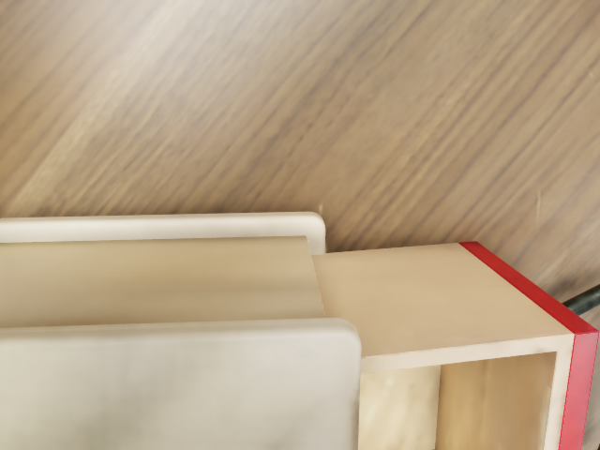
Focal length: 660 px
the camera and the spot at pixel (266, 314) less than 0.1m apart? Write 1 for yes and 0 for no. 0
the camera and the spot at pixel (119, 219) less than 0.5m apart? Write 1 for yes and 0 for no. 1
the camera and the spot at pixel (73, 245) less than 0.5m apart? Write 1 for yes and 0 for no. 1
